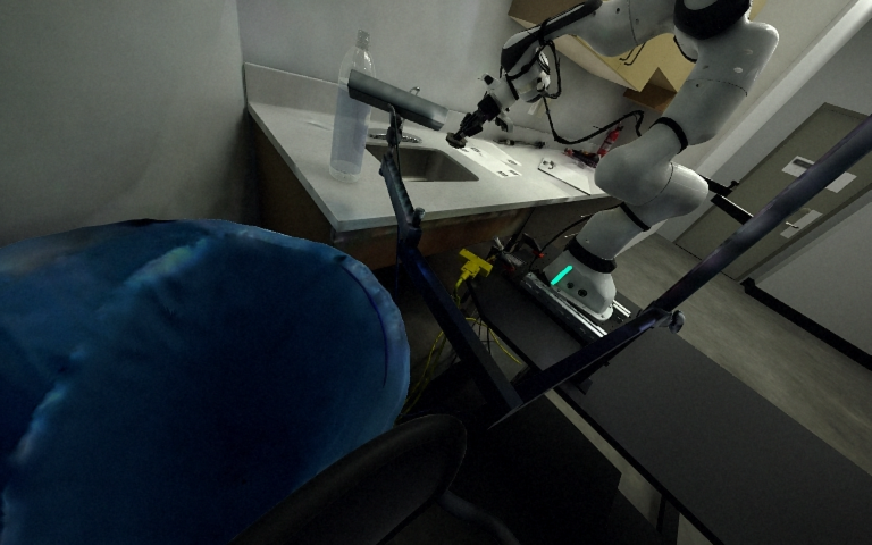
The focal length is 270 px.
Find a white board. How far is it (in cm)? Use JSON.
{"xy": [572, 176], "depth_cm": 159.7}
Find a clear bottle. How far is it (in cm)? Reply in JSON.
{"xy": [343, 164], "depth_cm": 63.0}
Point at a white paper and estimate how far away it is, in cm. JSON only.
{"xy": [493, 165], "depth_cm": 122.3}
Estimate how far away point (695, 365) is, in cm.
85.1
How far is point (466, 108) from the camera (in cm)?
136.2
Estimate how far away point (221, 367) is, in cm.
64.8
